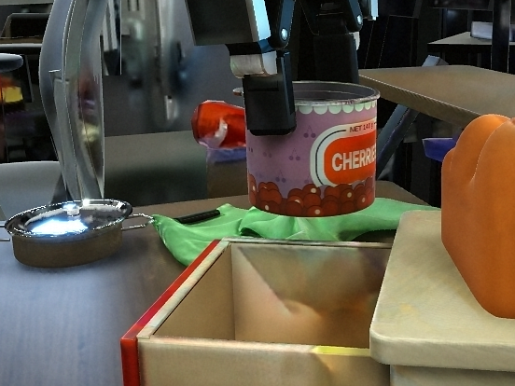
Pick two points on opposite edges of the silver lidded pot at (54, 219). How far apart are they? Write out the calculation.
Actual size ~ 9.8 cm
Edges: (12, 225), (132, 208)
Size in the image = sqrt((132 - 12)**2 + (225 - 208)**2) = 121 px
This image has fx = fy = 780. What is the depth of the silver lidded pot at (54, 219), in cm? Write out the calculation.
Distance = focal length * actual size / size in the image = 780 * 9.8 / 121 = 63.2 cm
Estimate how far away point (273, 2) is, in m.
0.332
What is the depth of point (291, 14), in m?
0.338
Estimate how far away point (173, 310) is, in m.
0.333
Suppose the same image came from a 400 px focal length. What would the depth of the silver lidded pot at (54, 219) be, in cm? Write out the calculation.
Distance = focal length * actual size / size in the image = 400 * 9.8 / 121 = 32.4 cm
